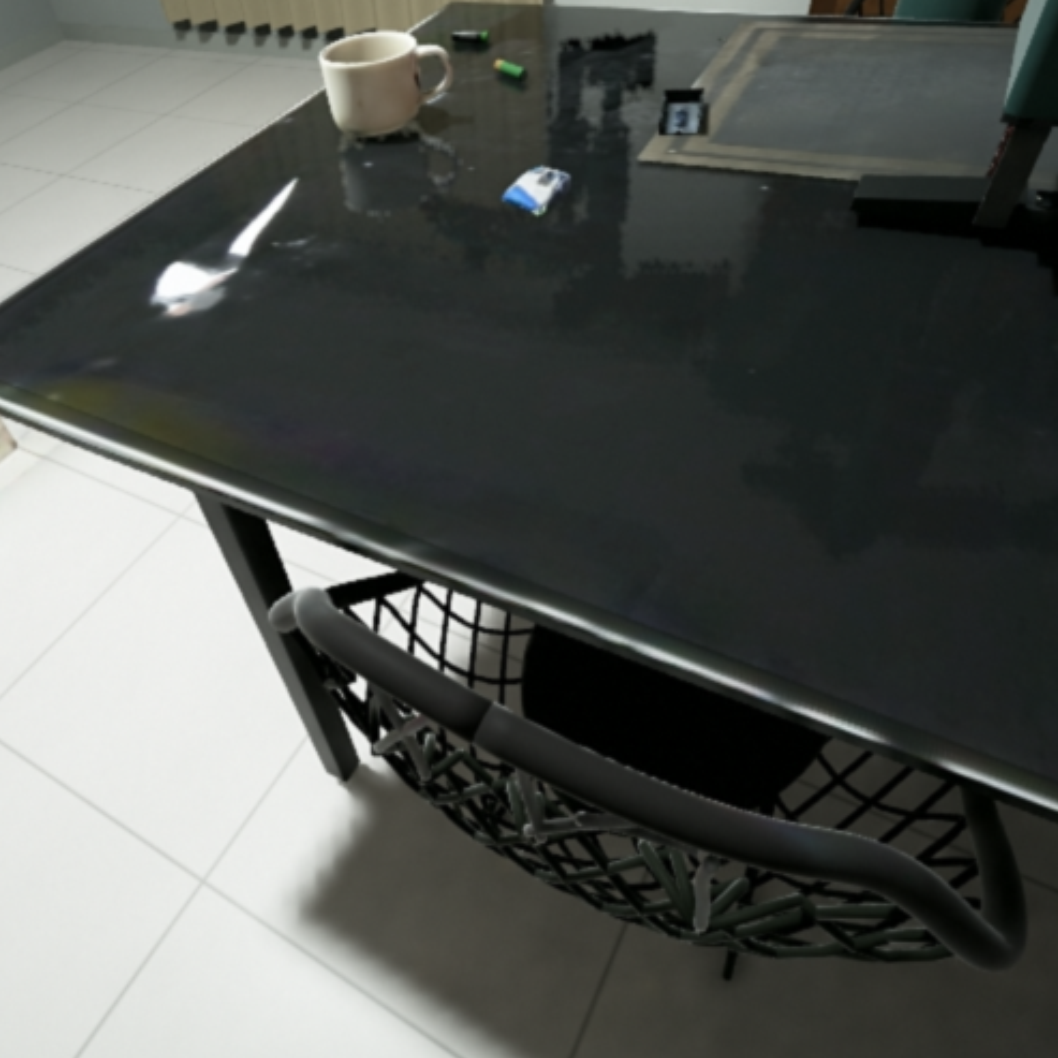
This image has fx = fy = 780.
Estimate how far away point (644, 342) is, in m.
0.485
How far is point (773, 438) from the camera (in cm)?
41.8
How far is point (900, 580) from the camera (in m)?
0.352
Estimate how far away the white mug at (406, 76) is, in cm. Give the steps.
Real size ≈ 11.5 cm
Opposite edges: (326, 93), (452, 68)
Size in pixels = √((452 - 326)² + (93 - 68)²) = 128 px
Depth = focal length × real size / size in pixels = 780 × 11.5 / 128 = 70.1 cm
